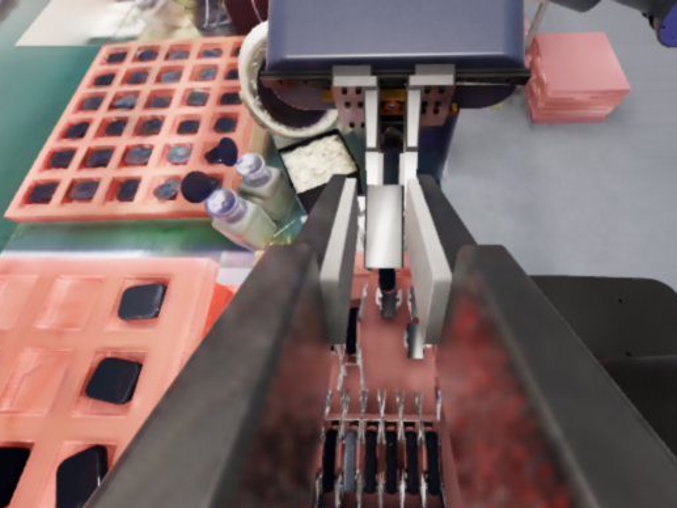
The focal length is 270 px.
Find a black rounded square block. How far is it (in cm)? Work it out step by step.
Position in the image: (113, 386)
Edge pixels: (93, 373), (136, 386)
Size in pixels = √((136 − 93)² + (386 − 373)²) = 45 px
Actual size ≈ 4.1 cm
Depth = focal length × actual size / size in pixels = 270 × 4.1 / 45 = 24.6 cm
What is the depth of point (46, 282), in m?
0.272
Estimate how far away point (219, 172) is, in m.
0.449
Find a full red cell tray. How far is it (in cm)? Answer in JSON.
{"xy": [94, 210], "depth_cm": 42.9}
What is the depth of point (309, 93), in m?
0.181
